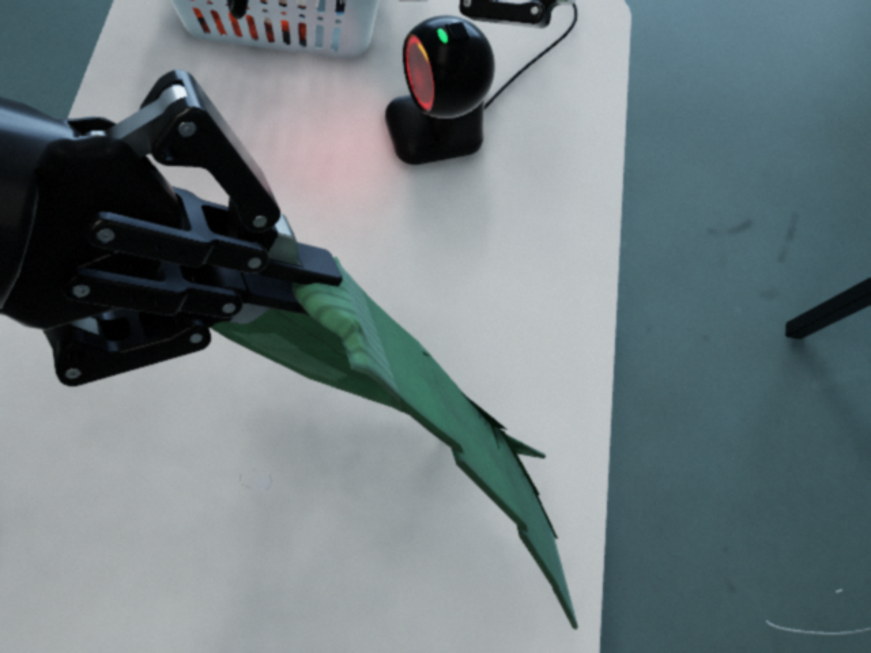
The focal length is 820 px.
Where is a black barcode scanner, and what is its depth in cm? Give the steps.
Position in the image: (462, 52)
Opposite edges: (428, 162), (452, 15)
Span in pixels = √((452 − 428)² + (162 − 15)²) = 149 px
True span ≈ 15.5 cm
Distance = focal length × true span / span in pixels = 820 × 15.5 / 149 = 85.3 cm
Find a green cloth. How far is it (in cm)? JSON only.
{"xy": [342, 332], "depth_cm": 33.7}
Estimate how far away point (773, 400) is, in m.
1.637
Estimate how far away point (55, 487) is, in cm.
72.1
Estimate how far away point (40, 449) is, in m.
0.733
